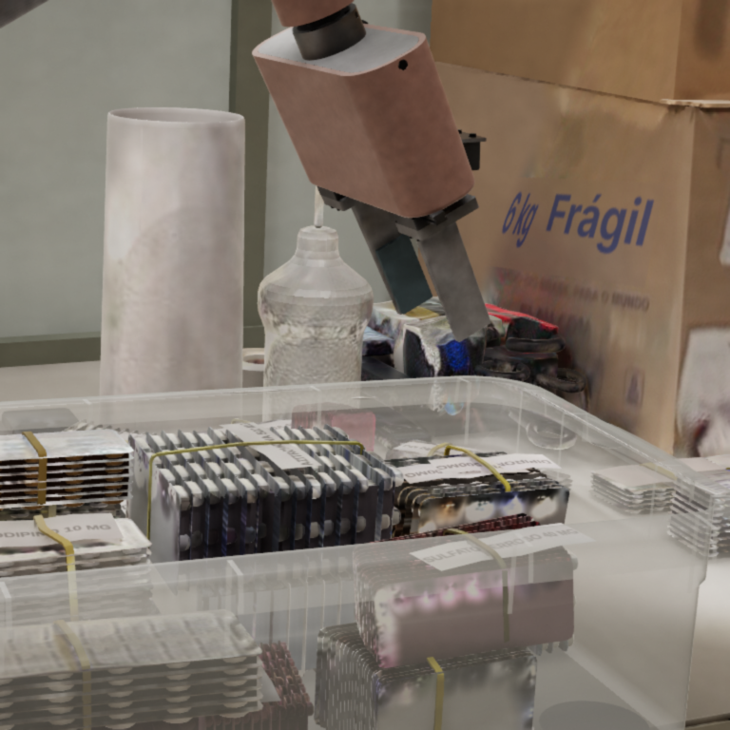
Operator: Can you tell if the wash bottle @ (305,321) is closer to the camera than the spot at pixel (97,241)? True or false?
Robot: True
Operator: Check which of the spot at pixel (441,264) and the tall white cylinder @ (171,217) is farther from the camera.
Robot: tall white cylinder @ (171,217)
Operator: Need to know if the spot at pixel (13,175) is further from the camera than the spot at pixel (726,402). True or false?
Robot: True
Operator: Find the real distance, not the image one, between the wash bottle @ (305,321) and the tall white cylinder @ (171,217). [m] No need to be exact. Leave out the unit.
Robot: 0.12
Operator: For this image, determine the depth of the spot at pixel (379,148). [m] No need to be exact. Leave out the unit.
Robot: 0.87
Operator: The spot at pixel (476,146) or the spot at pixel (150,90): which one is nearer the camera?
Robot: spot at pixel (476,146)
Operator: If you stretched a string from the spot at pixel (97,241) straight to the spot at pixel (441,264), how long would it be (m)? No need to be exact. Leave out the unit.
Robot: 0.56
